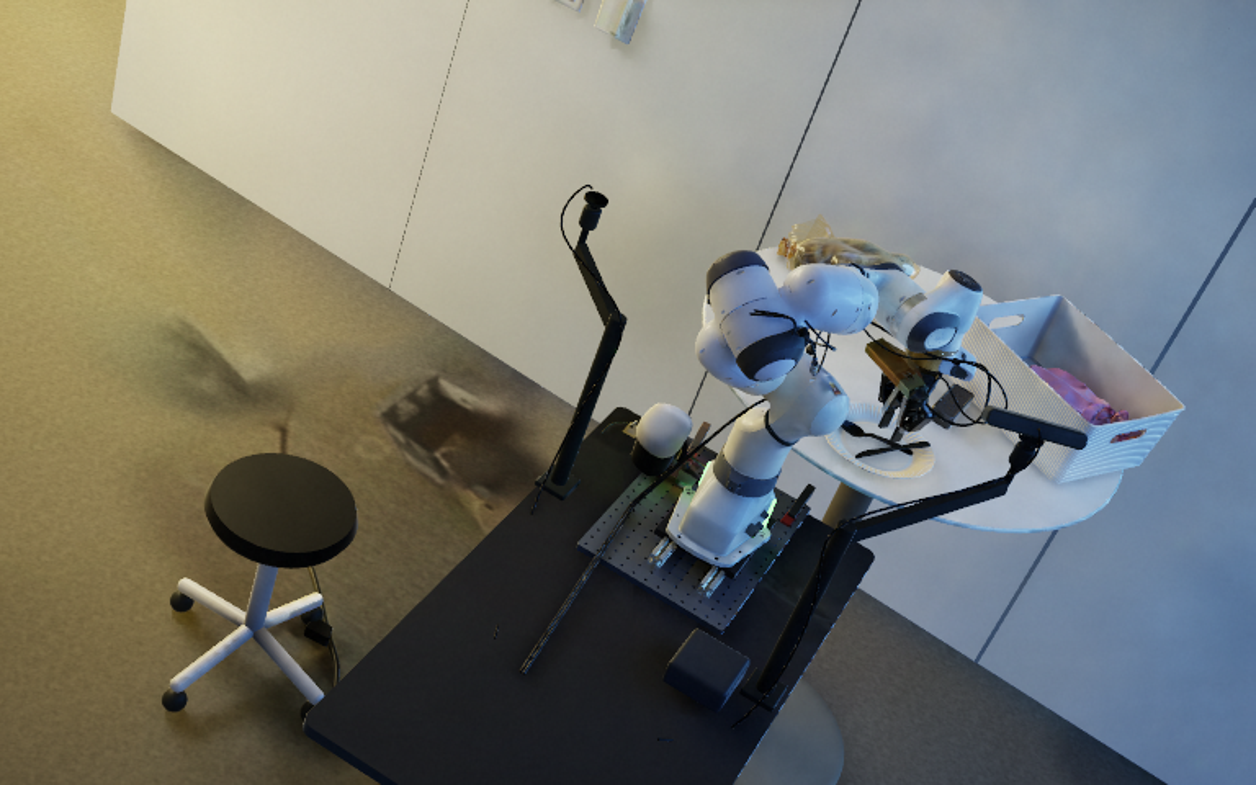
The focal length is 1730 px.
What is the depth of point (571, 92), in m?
4.526
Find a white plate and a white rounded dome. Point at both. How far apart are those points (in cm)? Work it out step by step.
White plate: pixel (926, 460), depth ≈ 327.8 cm
White rounded dome: pixel (671, 432), depth ≈ 327.2 cm
Gap across the image ≈ 48.8 cm
Depth gap = 327.8 - 327.2 = 0.6 cm
Total distance = √(gap across the image² + depth gap²) = √(48.8² + 0.6²) = 48.8 cm
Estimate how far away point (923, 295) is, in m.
2.998
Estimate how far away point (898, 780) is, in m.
4.178
